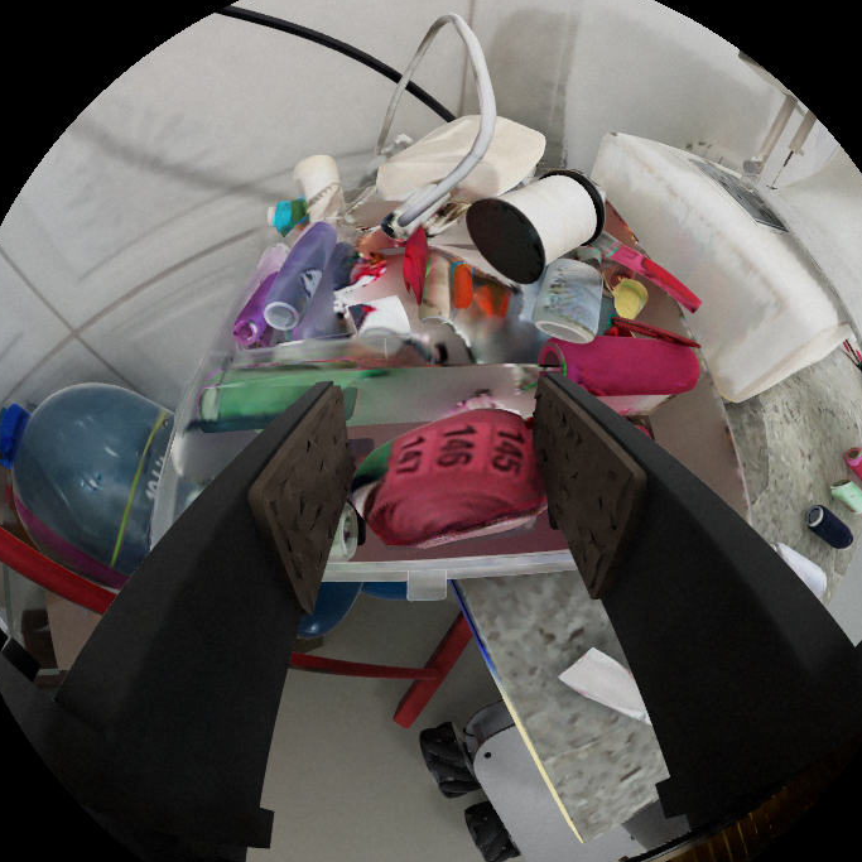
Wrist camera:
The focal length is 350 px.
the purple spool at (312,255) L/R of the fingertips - Left.
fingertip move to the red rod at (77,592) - 261 millimetres to the left, 113 millimetres down, 6 millimetres forward.
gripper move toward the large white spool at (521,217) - 21 millimetres to the right, 53 millimetres up, 16 millimetres forward.
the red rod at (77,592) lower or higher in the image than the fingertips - Lower.
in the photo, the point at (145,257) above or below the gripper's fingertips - Above.
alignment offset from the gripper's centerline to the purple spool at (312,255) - 38 millimetres to the left, 46 millimetres up.
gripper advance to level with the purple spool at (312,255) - 33 millimetres.
